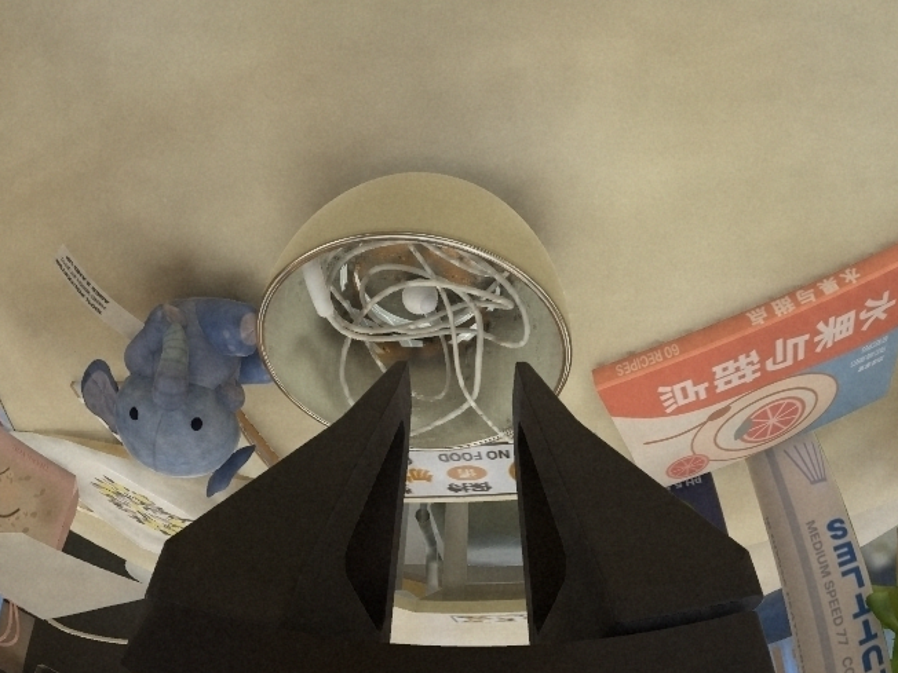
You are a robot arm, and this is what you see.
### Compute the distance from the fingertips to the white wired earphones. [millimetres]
approx. 64mm

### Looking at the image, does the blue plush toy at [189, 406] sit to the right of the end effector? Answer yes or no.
no

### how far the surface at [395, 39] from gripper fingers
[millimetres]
approx. 117mm

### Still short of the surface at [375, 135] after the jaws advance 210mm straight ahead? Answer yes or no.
no

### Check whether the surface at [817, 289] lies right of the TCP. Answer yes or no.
yes

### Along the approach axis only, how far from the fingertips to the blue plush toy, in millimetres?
approx. 38mm

